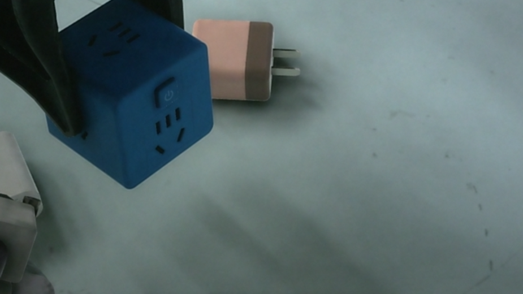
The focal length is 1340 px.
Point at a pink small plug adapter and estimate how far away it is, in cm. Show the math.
Position in the image: (233, 64)
Edge pixels: (244, 99), (247, 21)
Apparent size = √((247 - 244)² + (99 - 21)²) = 78 px
True size ≈ 4.5 cm
Depth = focal length × true size / apparent size = 1340 × 4.5 / 78 = 77.3 cm
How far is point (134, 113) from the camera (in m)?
0.616
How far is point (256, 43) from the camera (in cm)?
74.1
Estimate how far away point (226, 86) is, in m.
0.737
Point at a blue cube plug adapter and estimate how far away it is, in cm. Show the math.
Position in the image: (151, 73)
Edge pixels: (81, 155), (175, 24)
Apparent size = √((175 - 81)² + (155 - 24)²) = 161 px
True size ≈ 7.9 cm
Depth = focal length × true size / apparent size = 1340 × 7.9 / 161 = 65.8 cm
